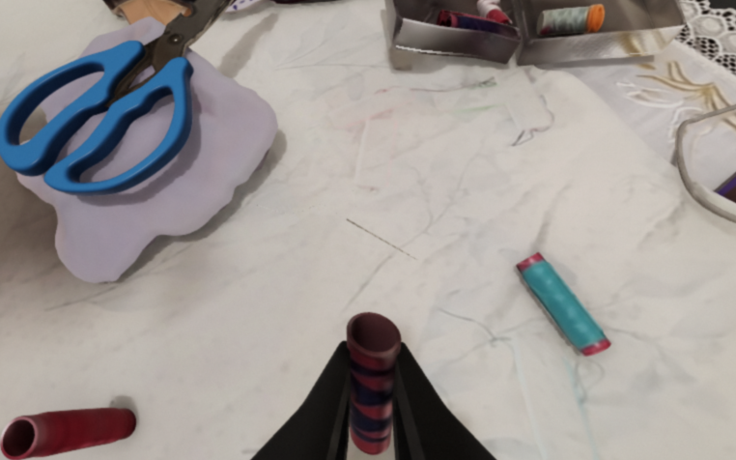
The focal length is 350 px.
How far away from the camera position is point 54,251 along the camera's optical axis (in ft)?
0.71

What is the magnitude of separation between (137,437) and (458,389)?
0.16 meters

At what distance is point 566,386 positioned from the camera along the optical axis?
18.1 centimetres

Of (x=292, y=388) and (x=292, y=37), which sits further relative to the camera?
(x=292, y=37)

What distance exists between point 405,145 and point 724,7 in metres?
0.34

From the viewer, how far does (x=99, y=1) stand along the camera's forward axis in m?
0.32

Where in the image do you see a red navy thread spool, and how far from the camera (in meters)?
(375,385), 0.096 meters

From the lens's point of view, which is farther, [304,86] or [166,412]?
[304,86]

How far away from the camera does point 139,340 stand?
0.633ft

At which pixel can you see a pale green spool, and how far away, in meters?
(592, 24), 0.266 meters

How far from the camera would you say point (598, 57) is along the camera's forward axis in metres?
0.27

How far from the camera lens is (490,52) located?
0.26 meters

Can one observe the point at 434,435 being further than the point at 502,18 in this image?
No

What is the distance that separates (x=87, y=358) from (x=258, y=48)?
25.3 centimetres

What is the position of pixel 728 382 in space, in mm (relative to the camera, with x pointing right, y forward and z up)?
(182, 175, -77)

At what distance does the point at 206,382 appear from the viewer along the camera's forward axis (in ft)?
0.60

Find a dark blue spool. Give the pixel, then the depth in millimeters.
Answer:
(502, 30), 245 millimeters

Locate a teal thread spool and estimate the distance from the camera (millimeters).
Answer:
[560, 297], 184 millimeters

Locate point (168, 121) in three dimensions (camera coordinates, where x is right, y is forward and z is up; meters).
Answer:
(-0.118, 0.205, 0.065)

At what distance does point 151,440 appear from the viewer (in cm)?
17.3

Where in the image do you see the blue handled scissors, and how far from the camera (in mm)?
(34, 153), 183 mm

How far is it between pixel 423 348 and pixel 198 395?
12.2 centimetres
